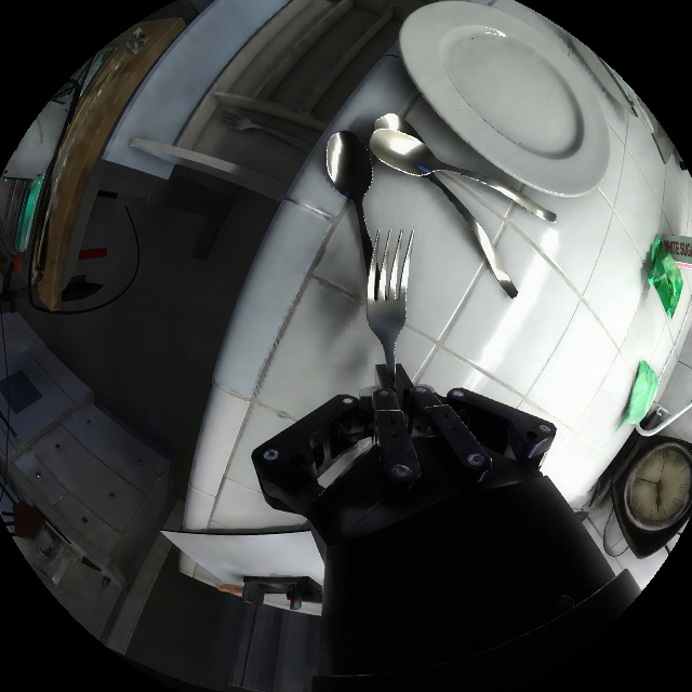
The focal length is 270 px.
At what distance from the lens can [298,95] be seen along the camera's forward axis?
0.855ft

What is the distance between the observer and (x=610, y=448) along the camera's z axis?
241 millimetres

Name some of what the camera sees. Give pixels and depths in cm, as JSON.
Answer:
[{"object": "black dial instrument", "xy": [613, 478], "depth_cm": 23.3}, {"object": "white plate", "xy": [497, 93], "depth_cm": 11.5}, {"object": "metal fork", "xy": [387, 323], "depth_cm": 15.6}]

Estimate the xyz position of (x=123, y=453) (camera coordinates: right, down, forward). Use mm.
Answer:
(-1342, 650, 1110)

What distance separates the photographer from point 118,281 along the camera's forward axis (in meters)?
1.055

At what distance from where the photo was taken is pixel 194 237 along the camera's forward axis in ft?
3.304

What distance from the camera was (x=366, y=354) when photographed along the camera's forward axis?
0.192m

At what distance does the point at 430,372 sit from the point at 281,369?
114mm

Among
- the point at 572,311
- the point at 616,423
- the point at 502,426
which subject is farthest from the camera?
the point at 616,423

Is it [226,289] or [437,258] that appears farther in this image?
[226,289]

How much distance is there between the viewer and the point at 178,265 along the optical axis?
1045 millimetres

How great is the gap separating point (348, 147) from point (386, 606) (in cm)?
20.2

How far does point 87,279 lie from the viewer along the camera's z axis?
1038mm

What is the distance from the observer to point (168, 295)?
109.0 centimetres

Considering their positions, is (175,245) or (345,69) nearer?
(345,69)

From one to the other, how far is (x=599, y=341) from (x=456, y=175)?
22.3cm

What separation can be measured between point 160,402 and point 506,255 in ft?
5.588

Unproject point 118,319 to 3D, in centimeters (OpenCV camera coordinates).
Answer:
(-130.5, -15.2, 112.2)
